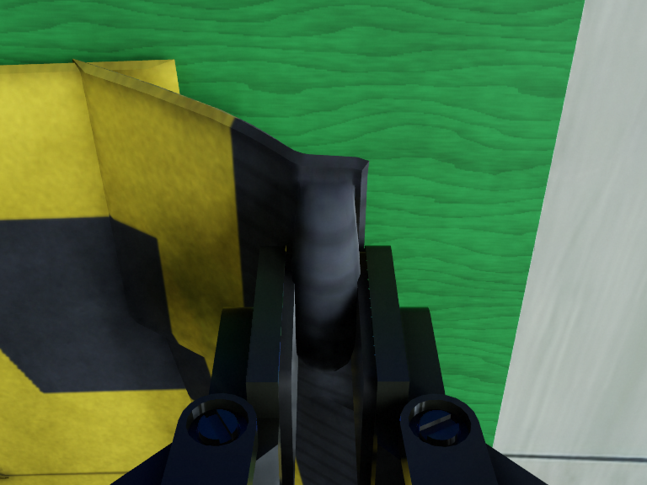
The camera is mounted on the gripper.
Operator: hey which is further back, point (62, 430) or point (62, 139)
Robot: Point (62, 430) is more distant.
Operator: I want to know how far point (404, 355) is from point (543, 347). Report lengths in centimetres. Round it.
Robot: It's about 24cm.
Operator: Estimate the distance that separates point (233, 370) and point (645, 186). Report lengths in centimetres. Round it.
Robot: Roughly 21cm in a straight line.
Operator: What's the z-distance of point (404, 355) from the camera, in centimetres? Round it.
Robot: 13cm, roughly.
